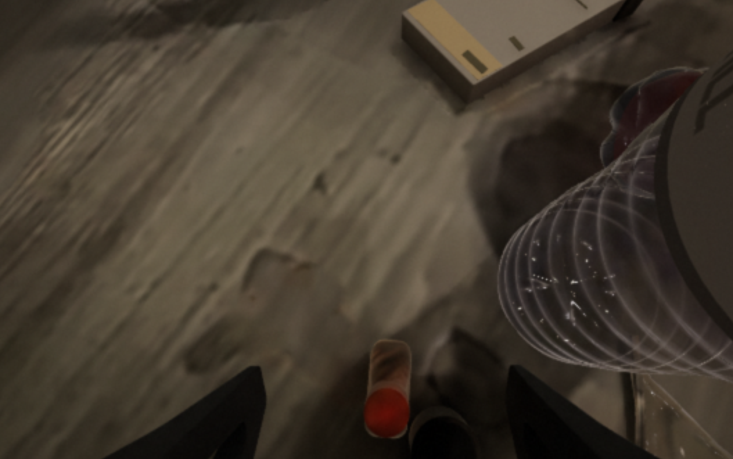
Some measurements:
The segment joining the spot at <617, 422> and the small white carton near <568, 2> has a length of 7.4 inches.
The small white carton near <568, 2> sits 6.8 inches from the camera.
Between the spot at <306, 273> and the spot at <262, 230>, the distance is 1.1 inches.
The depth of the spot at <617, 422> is 5.4 inches.
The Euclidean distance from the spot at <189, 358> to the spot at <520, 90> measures 7.7 inches.
